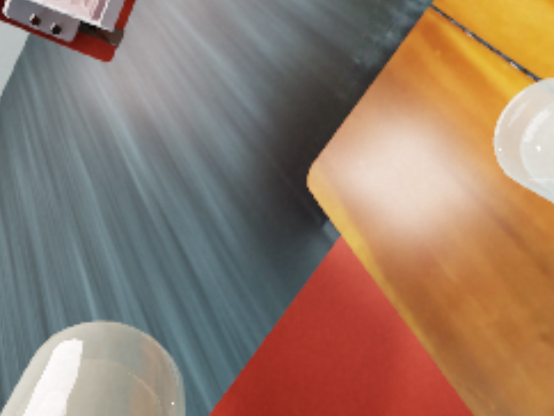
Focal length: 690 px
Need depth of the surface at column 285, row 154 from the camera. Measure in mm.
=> 1196
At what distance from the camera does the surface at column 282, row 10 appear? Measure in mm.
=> 1311
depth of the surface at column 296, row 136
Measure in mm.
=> 1185
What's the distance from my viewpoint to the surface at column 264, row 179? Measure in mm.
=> 1223
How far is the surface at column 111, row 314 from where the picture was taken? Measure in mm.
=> 1531
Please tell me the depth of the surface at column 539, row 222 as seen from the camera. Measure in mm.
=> 331
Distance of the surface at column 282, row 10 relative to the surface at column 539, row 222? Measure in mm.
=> 1058
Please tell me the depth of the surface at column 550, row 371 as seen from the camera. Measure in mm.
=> 311
